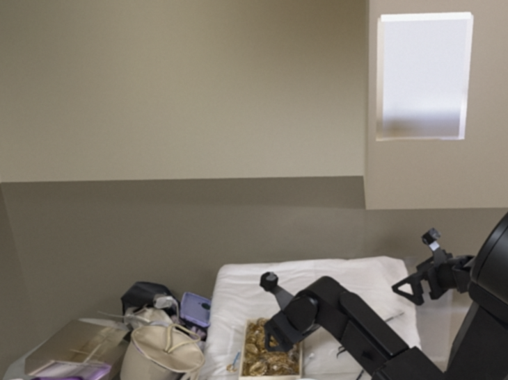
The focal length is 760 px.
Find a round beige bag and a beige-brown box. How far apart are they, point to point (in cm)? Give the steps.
Round beige bag: pixel (172, 376), depth ~ 139.1 cm
Beige-brown box: pixel (83, 349), depth ~ 146.7 cm
Offset in the image plane ~ 18.9 cm
Depth offset = 146.7 - 139.1 = 7.6 cm
Total distance = sqrt(offset in the image plane**2 + depth offset**2) = sqrt(18.9**2 + 7.6**2) = 20.4 cm
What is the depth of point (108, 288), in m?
1.929
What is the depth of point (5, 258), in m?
2.094
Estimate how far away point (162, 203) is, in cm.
236.9
